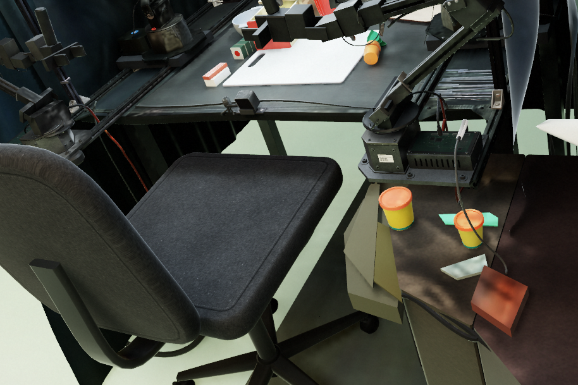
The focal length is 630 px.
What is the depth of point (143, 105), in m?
1.73
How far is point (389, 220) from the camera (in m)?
1.25
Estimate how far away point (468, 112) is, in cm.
126.1
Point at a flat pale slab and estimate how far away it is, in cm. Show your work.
Location: (452, 270)
Opposite edges: (448, 274), (486, 262)
Apparent size = √((486 − 448)² + (274 − 262)²) = 40 px
Physical size ≈ 7.1 cm
Distance from the camera = focal length × physical size / apparent size = 630 × 7.1 / 40 = 111.8 cm
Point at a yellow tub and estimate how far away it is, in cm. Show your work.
Location: (391, 197)
Opposite edges: (394, 187), (398, 230)
Apparent size = √((398 − 394)² + (230 − 187)²) = 43 px
Physical size ≈ 8.8 cm
Distance from the camera = focal length × physical size / apparent size = 630 × 8.8 / 43 = 128.9 cm
